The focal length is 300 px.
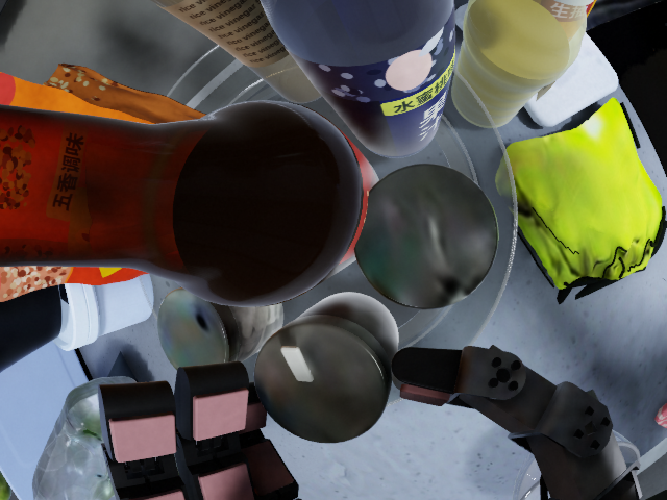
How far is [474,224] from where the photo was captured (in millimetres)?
122

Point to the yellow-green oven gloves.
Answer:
(612, 208)

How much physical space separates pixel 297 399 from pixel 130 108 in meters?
0.210

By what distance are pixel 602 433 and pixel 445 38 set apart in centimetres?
15.1

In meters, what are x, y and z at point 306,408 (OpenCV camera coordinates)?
(-0.013, 0.078, 0.133)

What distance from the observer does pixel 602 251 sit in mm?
170

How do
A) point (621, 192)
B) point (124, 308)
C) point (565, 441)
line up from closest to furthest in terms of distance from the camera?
point (565, 441) → point (621, 192) → point (124, 308)

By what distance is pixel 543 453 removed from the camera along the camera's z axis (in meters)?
0.086

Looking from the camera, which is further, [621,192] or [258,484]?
[621,192]

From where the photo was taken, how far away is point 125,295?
273 millimetres

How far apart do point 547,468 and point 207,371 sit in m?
0.149

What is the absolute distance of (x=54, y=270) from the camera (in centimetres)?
13.5

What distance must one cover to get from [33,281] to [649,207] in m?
0.462

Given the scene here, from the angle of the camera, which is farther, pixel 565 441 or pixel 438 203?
pixel 438 203

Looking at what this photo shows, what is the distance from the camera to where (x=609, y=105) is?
0.499 feet

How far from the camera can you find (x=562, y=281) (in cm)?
18.8

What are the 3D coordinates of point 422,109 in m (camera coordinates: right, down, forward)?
(0.037, -0.058, 0.113)

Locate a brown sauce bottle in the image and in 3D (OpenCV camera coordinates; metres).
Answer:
(198, 218), at (-0.036, -0.008, 0.074)

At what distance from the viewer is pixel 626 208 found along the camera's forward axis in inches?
6.24
